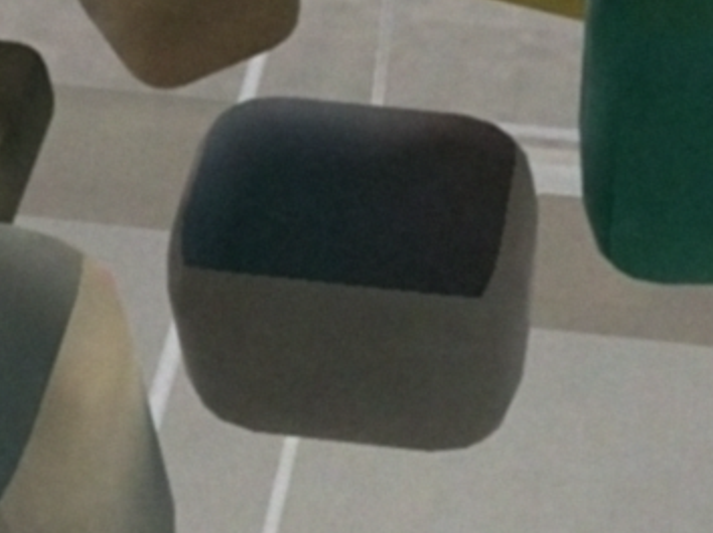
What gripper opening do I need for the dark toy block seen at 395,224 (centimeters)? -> 3.0 centimeters
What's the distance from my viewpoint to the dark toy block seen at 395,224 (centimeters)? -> The camera is 14.5 centimeters from the dark toy block seen at 395,224.
